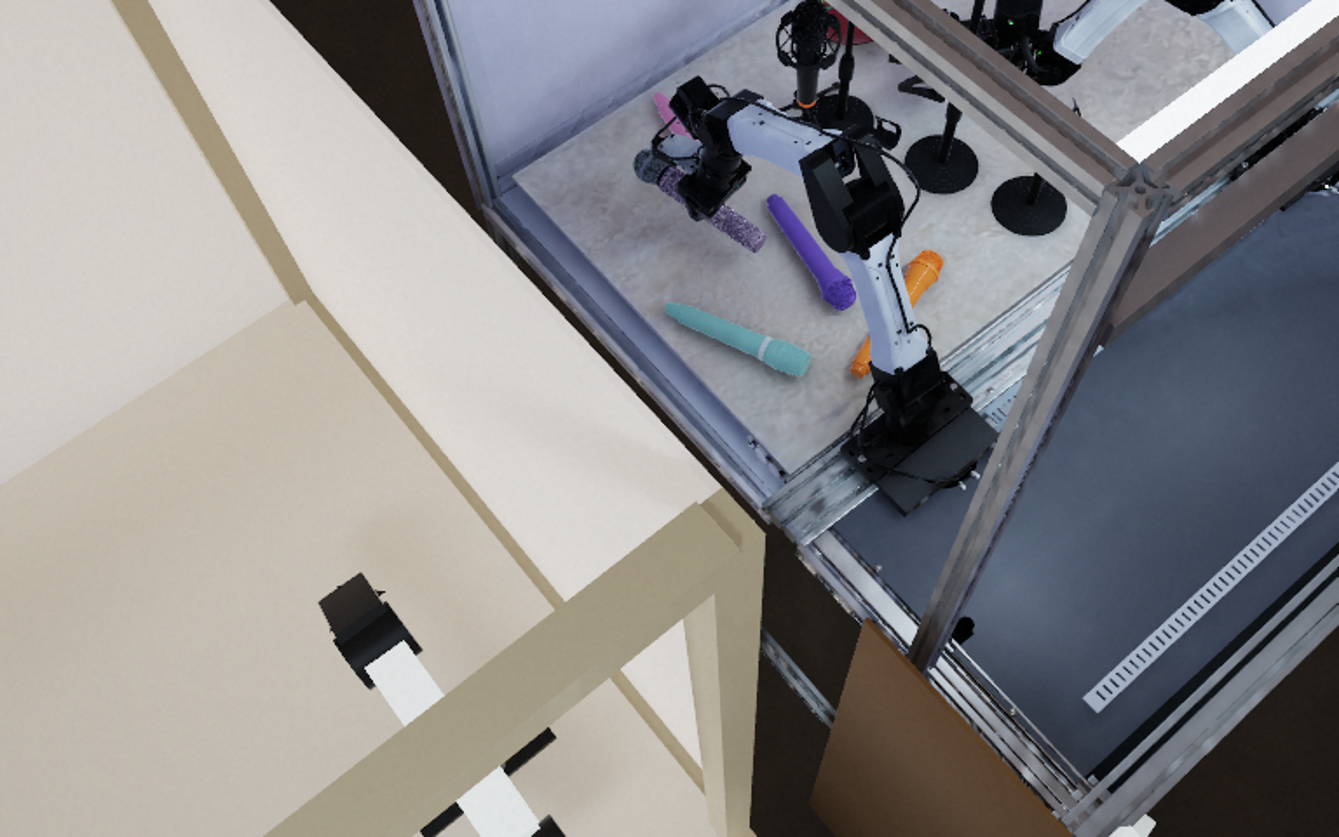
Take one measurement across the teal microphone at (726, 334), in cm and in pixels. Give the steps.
True span ≈ 23.8 cm
Endpoints: (664, 311), (808, 365)
Span in the image = √((808 - 664)² + (365 - 311)²) = 154 px
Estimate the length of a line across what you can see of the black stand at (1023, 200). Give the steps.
True span ≈ 11.4 cm
Endpoints: (1004, 181), (1052, 230)
Span in the image = √((1052 - 1004)² + (230 - 181)²) = 69 px
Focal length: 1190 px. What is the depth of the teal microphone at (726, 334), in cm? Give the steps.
Depth = focal length · true span / span in the image = 1190 · 23.8 / 154 = 183.9 cm
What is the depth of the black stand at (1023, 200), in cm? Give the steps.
Depth = focal length · true span / span in the image = 1190 · 11.4 / 69 = 196.6 cm
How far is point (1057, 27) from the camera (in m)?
1.856
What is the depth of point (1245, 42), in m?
1.722
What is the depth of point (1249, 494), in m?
1.634
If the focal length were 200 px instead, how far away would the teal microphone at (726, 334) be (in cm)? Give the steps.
Depth = focal length · true span / span in the image = 200 · 23.8 / 154 = 30.9 cm
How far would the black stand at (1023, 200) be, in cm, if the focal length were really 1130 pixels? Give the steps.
Depth = focal length · true span / span in the image = 1130 · 11.4 / 69 = 186.7 cm
